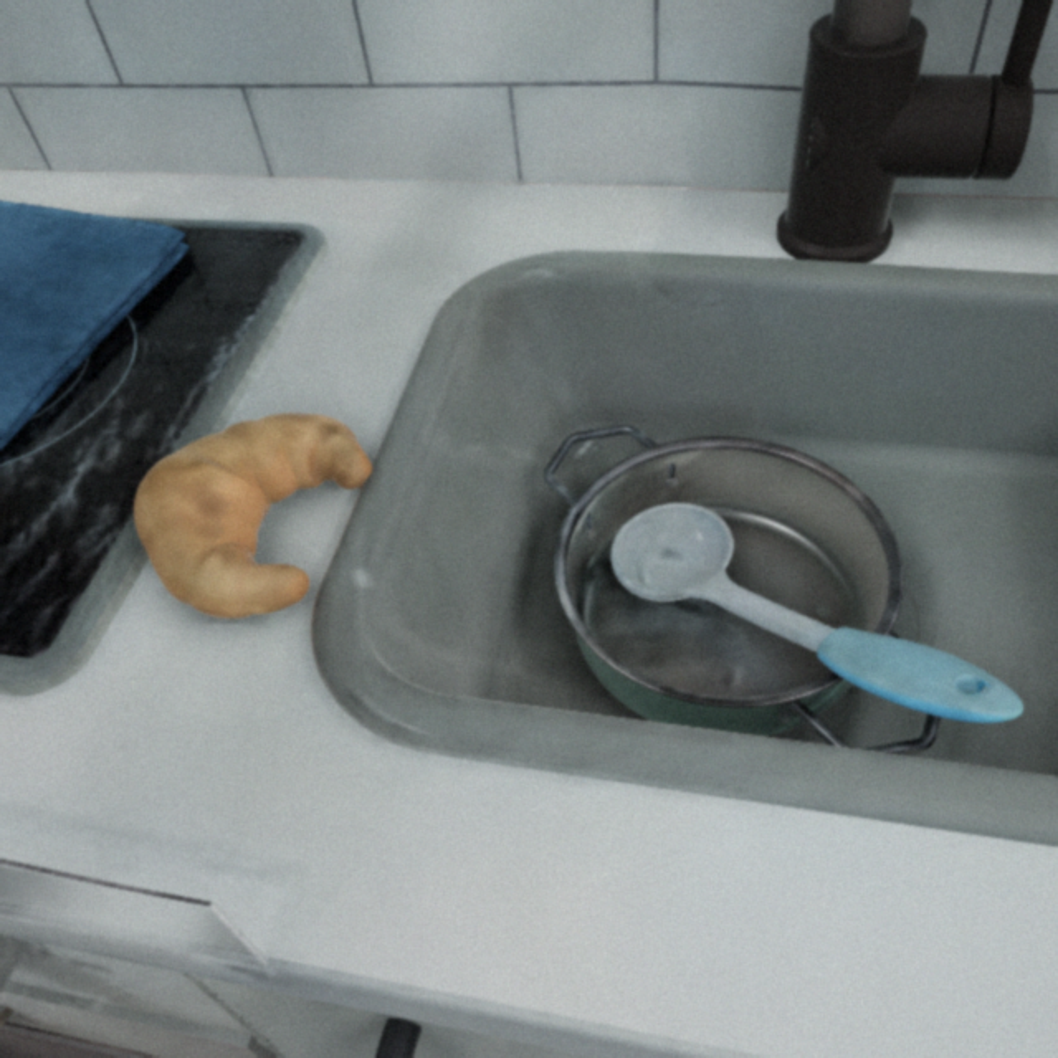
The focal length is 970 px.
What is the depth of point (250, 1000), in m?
0.26
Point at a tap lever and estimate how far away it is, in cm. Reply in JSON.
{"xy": [1010, 151], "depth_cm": 27.5}
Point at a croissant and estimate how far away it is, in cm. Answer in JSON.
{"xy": [176, 501], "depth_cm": 23.4}
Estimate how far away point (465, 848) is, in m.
0.19
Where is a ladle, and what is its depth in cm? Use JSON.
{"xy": [919, 678], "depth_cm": 22.8}
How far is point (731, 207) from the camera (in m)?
0.34
